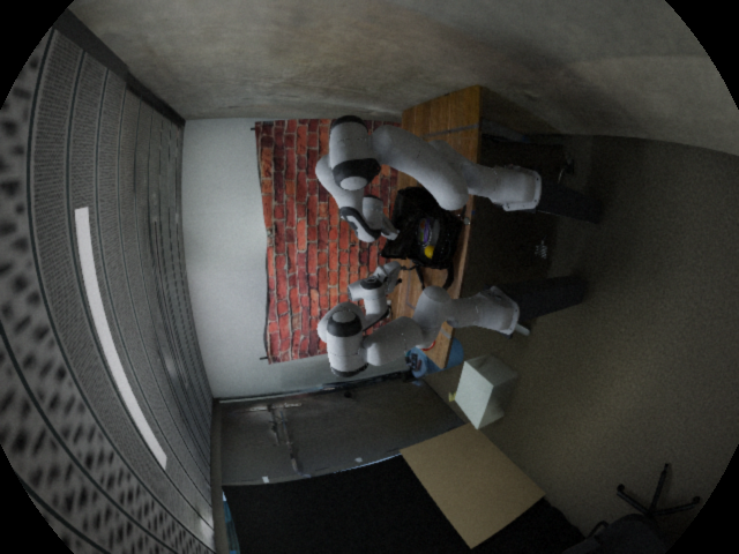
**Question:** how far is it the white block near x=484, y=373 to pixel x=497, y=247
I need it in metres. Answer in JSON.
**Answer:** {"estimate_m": 1.00}

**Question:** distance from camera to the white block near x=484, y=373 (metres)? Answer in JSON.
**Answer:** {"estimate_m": 1.91}

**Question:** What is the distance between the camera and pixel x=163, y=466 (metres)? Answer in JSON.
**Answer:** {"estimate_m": 0.87}

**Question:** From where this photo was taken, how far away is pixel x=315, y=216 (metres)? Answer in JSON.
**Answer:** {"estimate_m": 1.68}

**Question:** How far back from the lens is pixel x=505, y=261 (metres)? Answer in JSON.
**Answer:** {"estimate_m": 2.02}

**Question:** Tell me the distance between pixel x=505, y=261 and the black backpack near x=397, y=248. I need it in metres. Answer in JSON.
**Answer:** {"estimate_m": 1.12}

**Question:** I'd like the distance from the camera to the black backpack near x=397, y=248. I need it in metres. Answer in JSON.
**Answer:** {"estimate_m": 1.40}

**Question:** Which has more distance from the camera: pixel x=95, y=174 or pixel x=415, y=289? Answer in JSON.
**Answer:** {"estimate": "pixel x=415, y=289"}

